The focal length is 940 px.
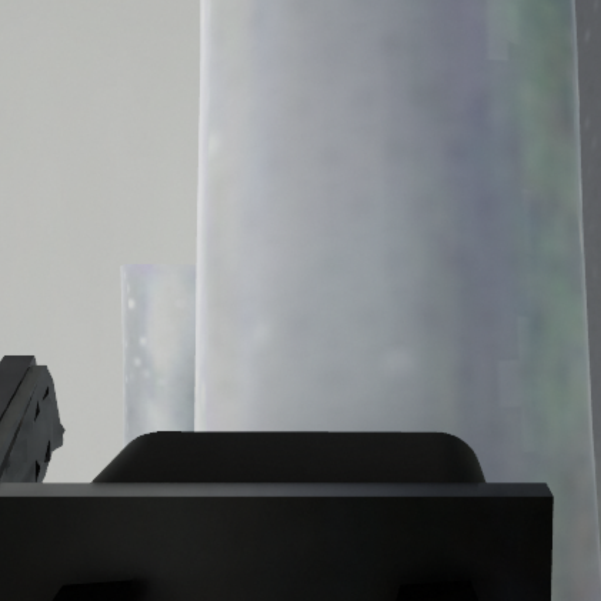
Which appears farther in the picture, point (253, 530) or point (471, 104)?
point (471, 104)

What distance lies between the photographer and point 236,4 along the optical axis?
116 millimetres

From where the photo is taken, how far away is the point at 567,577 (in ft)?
0.329

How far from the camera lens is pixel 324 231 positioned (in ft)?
0.340

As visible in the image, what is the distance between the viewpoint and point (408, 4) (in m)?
0.105

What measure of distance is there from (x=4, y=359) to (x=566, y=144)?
0.085 meters

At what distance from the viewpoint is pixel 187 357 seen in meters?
0.330

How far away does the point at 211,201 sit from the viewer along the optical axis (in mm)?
115

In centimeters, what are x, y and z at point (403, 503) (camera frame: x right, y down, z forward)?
(0.5, 1.0, 4.4)

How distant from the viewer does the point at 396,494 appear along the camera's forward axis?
0.145 feet

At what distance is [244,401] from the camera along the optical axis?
10.7 cm

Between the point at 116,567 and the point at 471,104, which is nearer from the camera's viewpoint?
the point at 116,567

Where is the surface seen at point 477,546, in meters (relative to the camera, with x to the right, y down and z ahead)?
(0.008, 0.012, 0.044)

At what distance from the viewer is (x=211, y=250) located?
0.114 m

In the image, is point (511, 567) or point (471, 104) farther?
point (471, 104)

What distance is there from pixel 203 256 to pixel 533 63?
4.6 centimetres

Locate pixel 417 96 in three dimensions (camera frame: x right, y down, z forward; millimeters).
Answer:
(13, -23, 103)

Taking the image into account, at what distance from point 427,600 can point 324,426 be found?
57mm

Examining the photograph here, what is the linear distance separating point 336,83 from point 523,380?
0.039 meters

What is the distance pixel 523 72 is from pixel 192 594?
0.261ft
